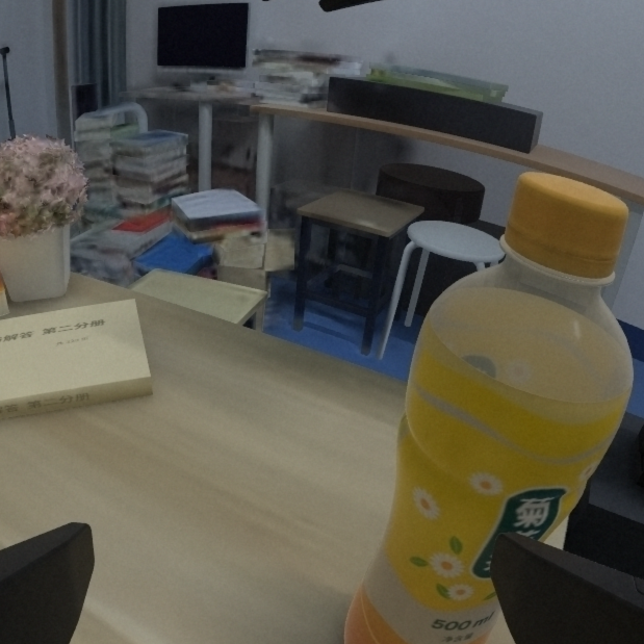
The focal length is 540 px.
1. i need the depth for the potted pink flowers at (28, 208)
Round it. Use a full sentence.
Seen from the camera, the potted pink flowers at (28, 208) lie at a depth of 43 cm.
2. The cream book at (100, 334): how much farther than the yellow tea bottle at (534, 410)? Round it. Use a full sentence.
Subtracting the depth of the yellow tea bottle at (534, 410) from that of the cream book at (100, 334) gives 30 cm.
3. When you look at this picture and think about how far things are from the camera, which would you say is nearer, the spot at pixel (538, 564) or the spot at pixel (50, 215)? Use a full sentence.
Of the two, the spot at pixel (538, 564) and the spot at pixel (50, 215), the one nearest the camera is the spot at pixel (538, 564).
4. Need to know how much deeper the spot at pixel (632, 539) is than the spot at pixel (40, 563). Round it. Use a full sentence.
Relative to the spot at pixel (40, 563), the spot at pixel (632, 539) is further back by 25 cm.
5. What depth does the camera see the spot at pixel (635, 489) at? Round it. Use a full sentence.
The distance from the camera to the spot at pixel (635, 489) comes out to 34 cm.
